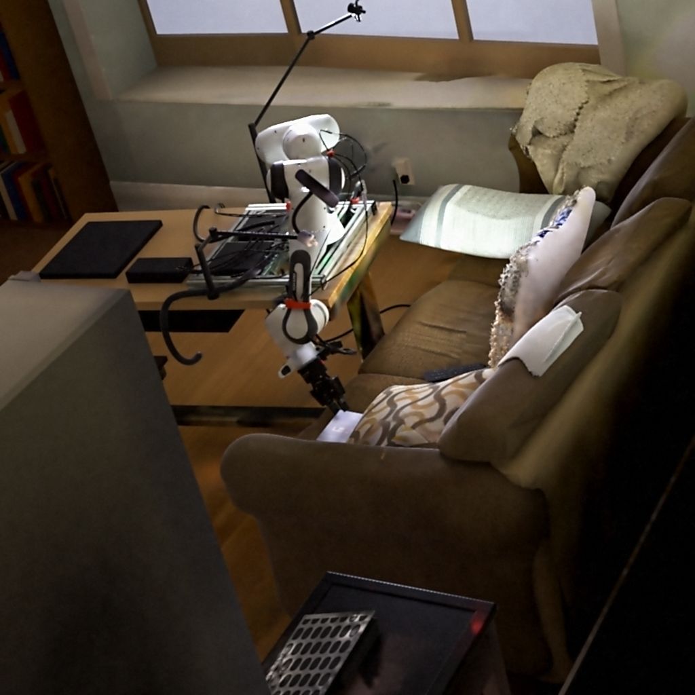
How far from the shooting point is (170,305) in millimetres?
4809

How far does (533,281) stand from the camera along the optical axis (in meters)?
4.287

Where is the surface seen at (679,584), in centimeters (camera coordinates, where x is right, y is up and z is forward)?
(92.1, -65.5, 429.2)

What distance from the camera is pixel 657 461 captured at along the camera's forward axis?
171.35 inches

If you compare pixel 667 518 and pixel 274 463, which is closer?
pixel 274 463

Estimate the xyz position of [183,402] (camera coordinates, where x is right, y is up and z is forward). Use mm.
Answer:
(-604, -201, 5711)

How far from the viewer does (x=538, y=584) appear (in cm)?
379.9

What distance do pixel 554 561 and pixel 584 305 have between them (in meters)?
0.665

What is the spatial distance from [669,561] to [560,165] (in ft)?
4.859

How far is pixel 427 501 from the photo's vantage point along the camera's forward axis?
3714mm

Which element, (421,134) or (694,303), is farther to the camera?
(421,134)

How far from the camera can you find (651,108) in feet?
16.602

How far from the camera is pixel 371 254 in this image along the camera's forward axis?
16.188ft

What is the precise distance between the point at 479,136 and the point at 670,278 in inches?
72.60

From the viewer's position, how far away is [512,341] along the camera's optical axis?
4452mm

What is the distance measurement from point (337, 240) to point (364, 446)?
1074 millimetres

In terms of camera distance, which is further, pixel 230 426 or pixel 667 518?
pixel 230 426
